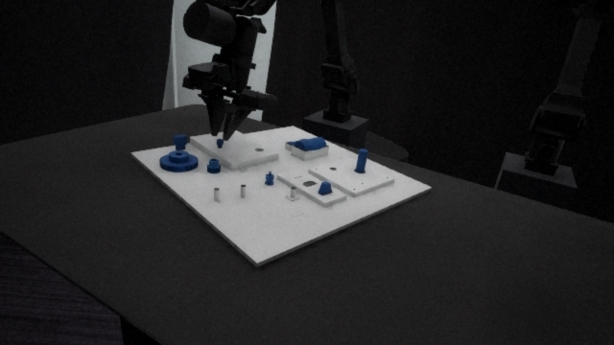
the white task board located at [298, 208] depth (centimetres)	57
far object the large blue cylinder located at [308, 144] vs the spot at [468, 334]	large blue cylinder located at [308, 144]
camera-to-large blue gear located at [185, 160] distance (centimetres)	65
